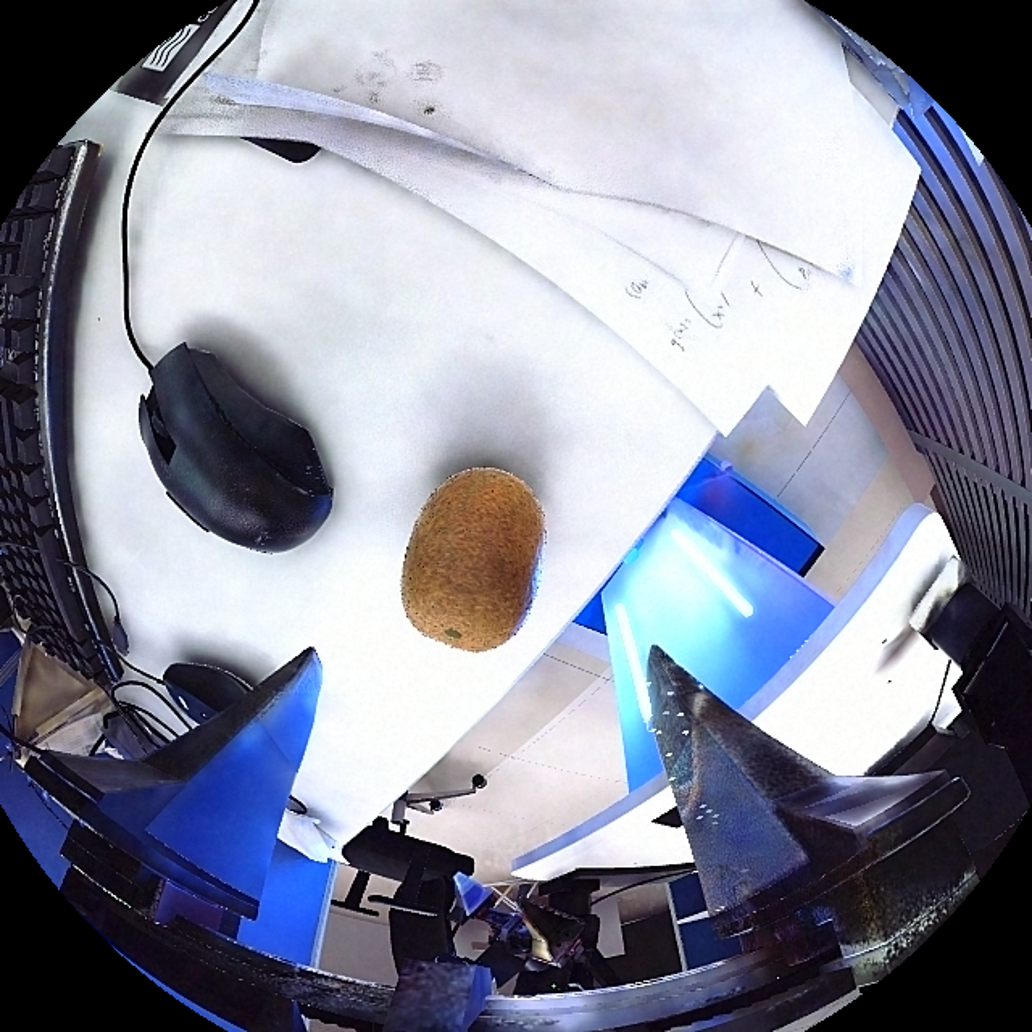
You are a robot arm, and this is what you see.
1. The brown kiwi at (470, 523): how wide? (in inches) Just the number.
1.9
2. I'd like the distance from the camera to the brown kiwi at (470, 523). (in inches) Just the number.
5.1
